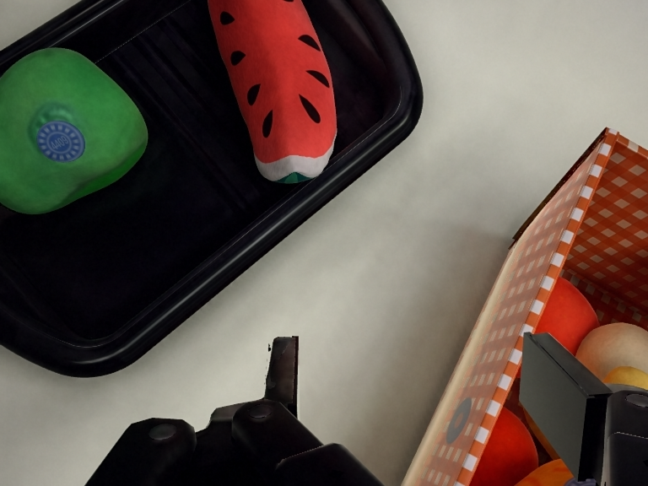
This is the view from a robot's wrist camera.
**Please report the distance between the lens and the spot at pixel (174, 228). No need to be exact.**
Roughly 30cm.

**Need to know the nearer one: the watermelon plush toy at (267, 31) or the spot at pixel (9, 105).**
It's the spot at pixel (9, 105).

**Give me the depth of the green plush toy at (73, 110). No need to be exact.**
Roughly 25cm.

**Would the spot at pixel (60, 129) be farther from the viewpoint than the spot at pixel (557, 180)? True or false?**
false

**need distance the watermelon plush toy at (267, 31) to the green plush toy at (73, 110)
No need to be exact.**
Just about 10cm.

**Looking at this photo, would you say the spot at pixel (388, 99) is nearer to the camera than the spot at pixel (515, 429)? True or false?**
false

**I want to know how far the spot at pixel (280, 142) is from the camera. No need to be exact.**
About 27cm from the camera.

